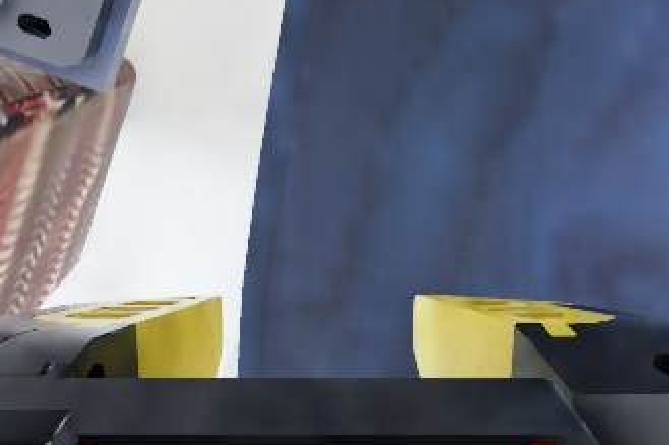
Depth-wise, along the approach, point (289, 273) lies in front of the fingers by 10.1 cm.
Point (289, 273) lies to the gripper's left.
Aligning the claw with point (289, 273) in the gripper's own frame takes 1.1 cm to the left and 3.1 cm down.
